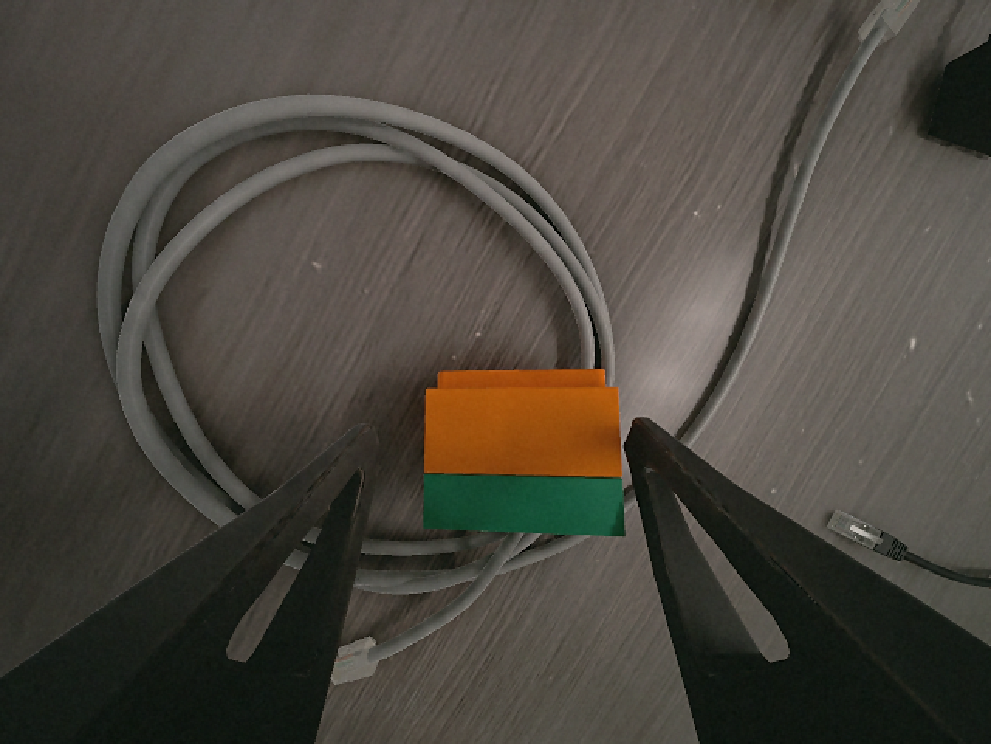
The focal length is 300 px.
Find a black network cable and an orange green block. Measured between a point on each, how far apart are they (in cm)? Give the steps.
Black network cable: pixel (884, 547), depth ≈ 16.8 cm
Orange green block: pixel (596, 506), depth ≈ 9.4 cm
Offset across the image ≈ 19.5 cm
Depth offset = 16.8 - 9.4 = 7.4 cm
Straight-line distance = sqrt(offset across the image^2 + depth offset^2) = sqrt(19.5^2 + 7.4^2) = 20.9 cm
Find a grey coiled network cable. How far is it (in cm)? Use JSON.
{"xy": [171, 168], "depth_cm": 10.4}
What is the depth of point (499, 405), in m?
0.10
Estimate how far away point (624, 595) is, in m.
0.16
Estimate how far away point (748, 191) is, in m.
0.15
